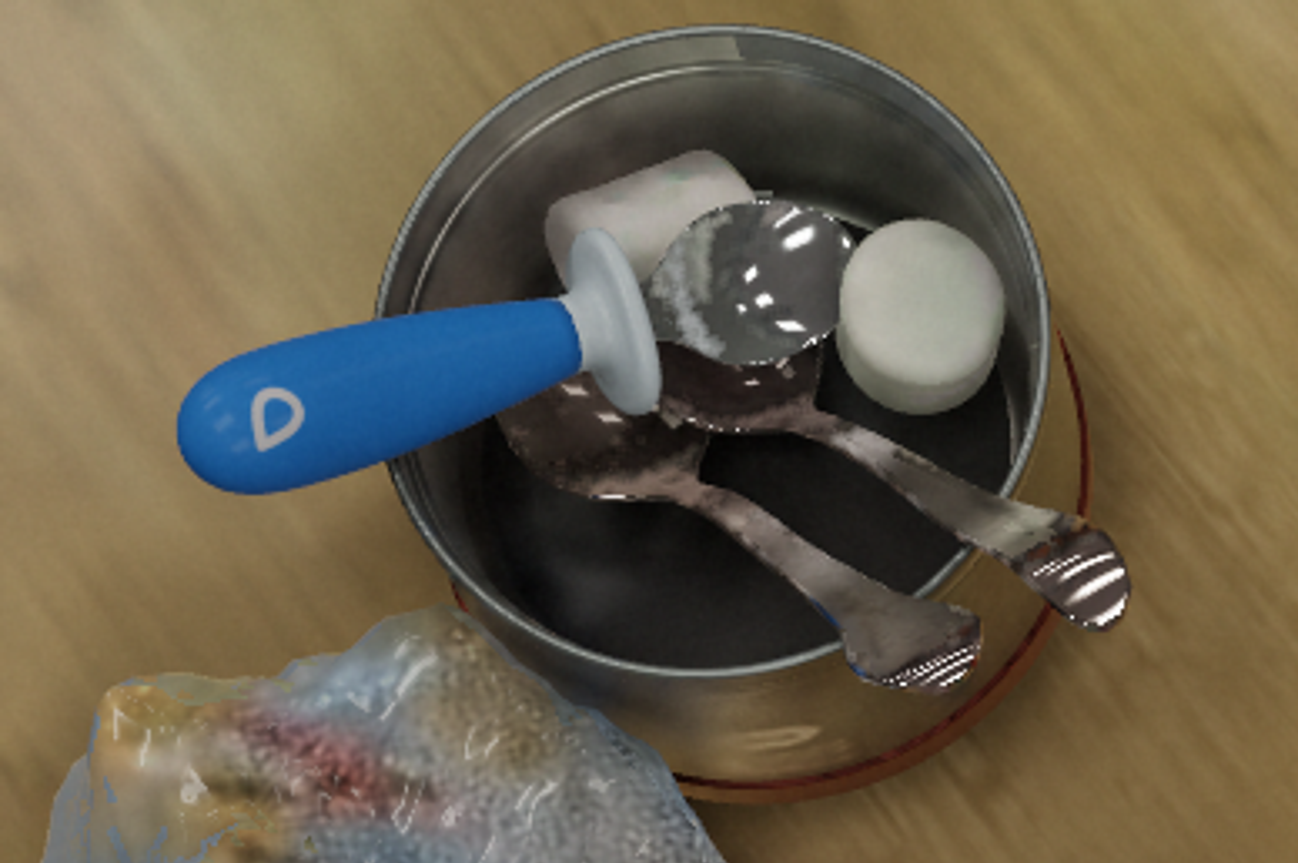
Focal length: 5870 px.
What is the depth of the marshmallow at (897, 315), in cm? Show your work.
Physical span ≈ 2.8 cm
Opposite edges: (840, 310), (1003, 325)
Span in pixels = sqrt((1003 - 840)^2 + (325 - 310)^2) = 164 px
Depth = focal length * physical span / span in pixels = 5870 * 2.8 / 164 = 100.2 cm
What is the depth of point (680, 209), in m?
1.002
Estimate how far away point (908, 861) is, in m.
1.031
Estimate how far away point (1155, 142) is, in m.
1.059
